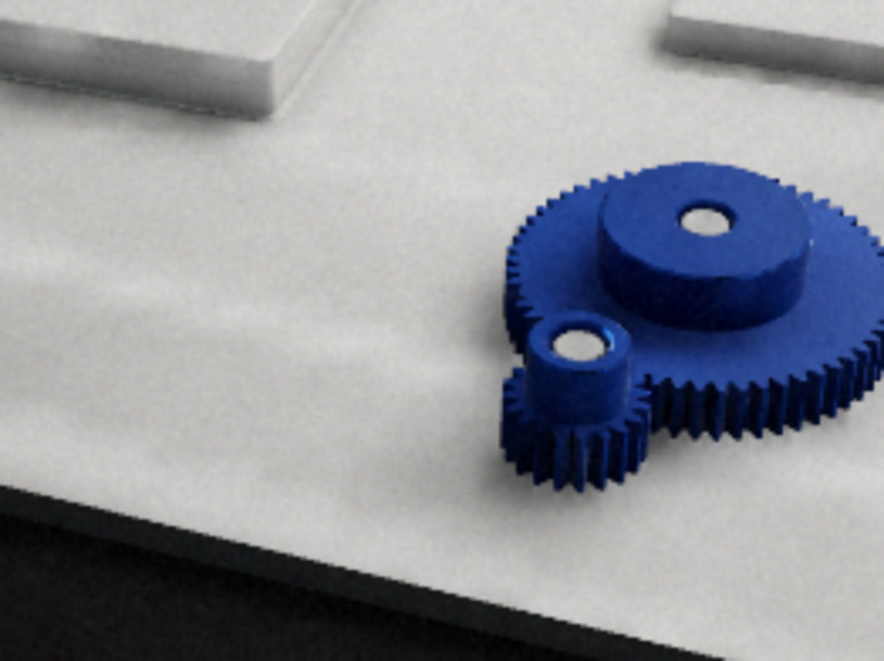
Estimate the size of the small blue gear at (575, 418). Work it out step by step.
Real size ≈ 2.7 cm
Endpoints: (575, 310), (575, 489)
Apparent size = 489 - 310 = 179 px
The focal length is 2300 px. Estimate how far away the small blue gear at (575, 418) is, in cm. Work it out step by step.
Depth = focal length · real size / apparent size = 2300 · 2.7 / 179 = 34.7 cm
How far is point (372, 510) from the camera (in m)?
0.346
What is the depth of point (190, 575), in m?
0.346
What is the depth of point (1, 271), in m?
0.403
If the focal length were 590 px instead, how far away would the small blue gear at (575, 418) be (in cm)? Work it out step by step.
Depth = focal length · real size / apparent size = 590 · 2.7 / 179 = 8.9 cm
